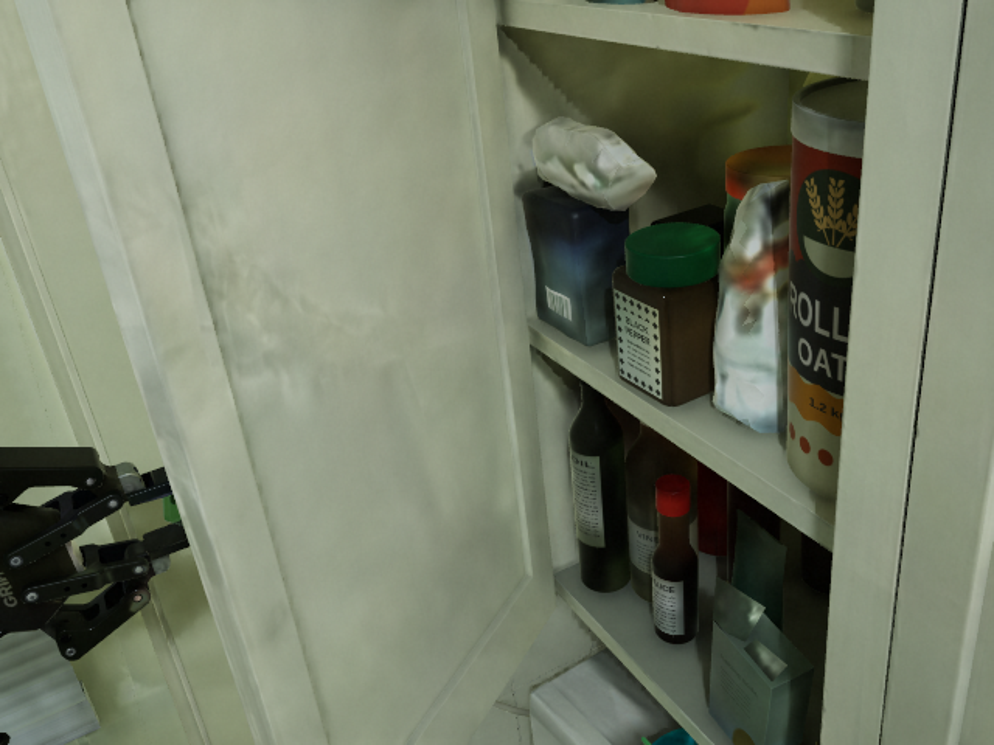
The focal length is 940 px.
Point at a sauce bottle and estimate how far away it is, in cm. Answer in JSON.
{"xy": [673, 553], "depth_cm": 86.8}
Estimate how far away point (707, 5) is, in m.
0.550
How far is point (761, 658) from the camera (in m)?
0.738
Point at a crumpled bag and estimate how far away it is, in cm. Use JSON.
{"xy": [566, 157], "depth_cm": 76.4}
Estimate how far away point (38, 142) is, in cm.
66.1
